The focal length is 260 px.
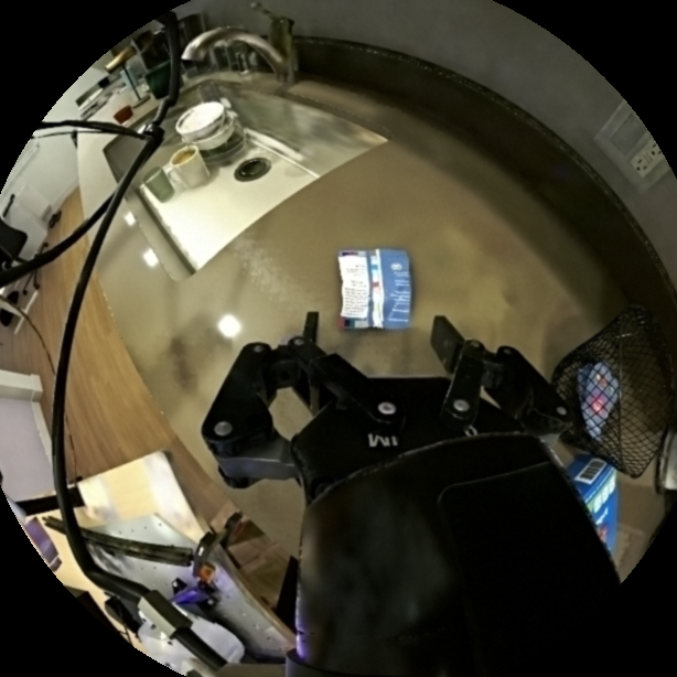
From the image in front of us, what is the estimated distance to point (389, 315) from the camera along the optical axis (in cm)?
22.8

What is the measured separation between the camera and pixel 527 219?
0.27 metres

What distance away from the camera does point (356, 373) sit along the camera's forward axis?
0.294 feet

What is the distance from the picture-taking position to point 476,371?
9.2cm

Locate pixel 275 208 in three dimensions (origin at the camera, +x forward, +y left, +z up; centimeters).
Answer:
(26.3, 7.3, 14.9)

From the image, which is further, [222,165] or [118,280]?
[222,165]

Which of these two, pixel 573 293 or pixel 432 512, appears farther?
pixel 573 293

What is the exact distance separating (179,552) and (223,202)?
724 millimetres

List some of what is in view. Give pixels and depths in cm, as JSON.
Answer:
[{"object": "black wire basket", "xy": [560, 437], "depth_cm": 19.8}, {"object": "white dishes", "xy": [199, 126], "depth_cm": 51.4}, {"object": "mug", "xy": [192, 167], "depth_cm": 48.4}]

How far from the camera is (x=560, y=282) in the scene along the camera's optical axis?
24.7 centimetres

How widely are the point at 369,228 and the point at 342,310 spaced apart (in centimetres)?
10.4

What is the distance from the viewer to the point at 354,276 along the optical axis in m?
0.23

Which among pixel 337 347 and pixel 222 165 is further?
pixel 222 165

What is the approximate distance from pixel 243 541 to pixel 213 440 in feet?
4.50

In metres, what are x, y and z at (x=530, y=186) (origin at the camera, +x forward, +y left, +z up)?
(0.291, -0.323, 0.257)

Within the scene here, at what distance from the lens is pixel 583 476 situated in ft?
0.50

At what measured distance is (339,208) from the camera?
26.3cm

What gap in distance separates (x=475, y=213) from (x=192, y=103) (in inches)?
35.19
